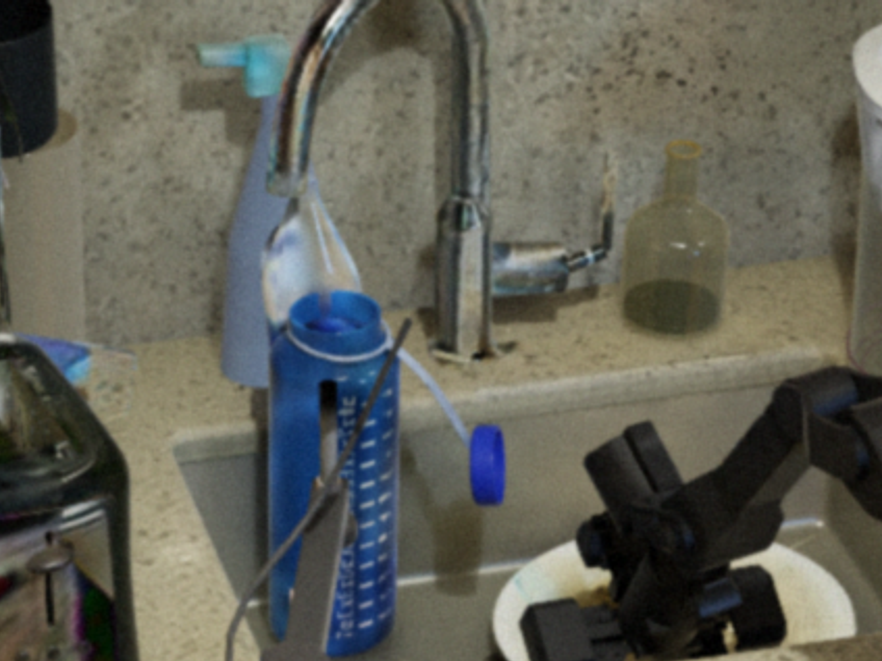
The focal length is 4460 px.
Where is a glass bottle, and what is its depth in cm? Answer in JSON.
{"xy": [658, 302], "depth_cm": 341.7}
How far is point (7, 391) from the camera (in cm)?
305.0
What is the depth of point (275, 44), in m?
3.26
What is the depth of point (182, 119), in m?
3.35
